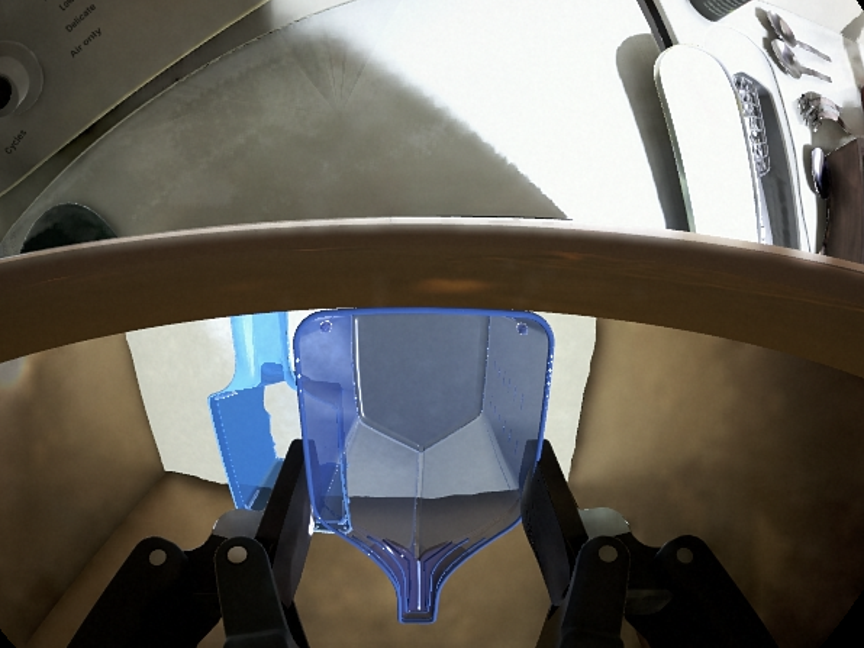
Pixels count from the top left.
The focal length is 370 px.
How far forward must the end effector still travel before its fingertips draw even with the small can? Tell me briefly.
The small can: 147 mm.
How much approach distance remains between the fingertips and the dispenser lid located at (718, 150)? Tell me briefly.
Around 122 mm forward.
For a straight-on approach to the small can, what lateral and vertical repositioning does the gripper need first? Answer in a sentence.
You'd go 236 mm to the right and 248 mm up.
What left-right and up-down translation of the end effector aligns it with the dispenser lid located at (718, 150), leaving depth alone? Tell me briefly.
210 mm to the right and 118 mm up.
